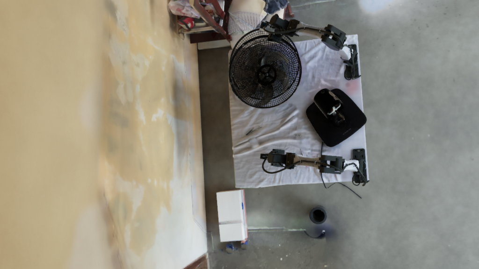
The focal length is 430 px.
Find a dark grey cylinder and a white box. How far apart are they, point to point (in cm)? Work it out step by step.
Dark grey cylinder: at (318, 214), depth ≈ 331.4 cm
White box: at (228, 213), depth ≈ 330.5 cm
Gap in the image plane ≈ 69.3 cm
Depth gap = 331.4 - 330.5 = 0.9 cm
Straight-line distance = √(gap in the image plane² + depth gap²) = √(69.3² + 0.9²) = 69.3 cm
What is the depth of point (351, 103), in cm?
250.5
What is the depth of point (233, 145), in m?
2.687
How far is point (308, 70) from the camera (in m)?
2.604
